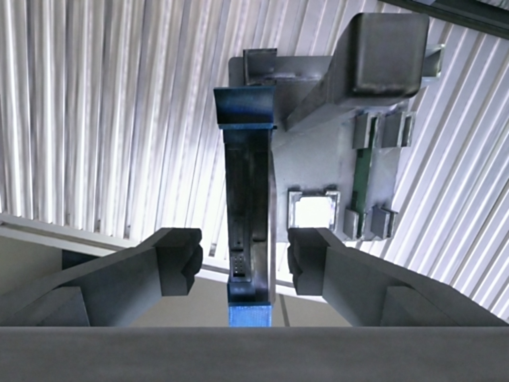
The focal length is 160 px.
the green memory module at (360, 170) horizontal side vs hand: Right.
point (28, 226) lateral offset from jaws: 30.4 cm to the left.
gap fingertips point (459, 24): 32.0 cm.
Tool tip up/down in camera frame to the green memory module: Up.
point (325, 96) offset left or right of the jaws: 4.1 cm to the right.
point (325, 96) vertical alignment error from the gripper axis, hand camera: 6.7 cm up.
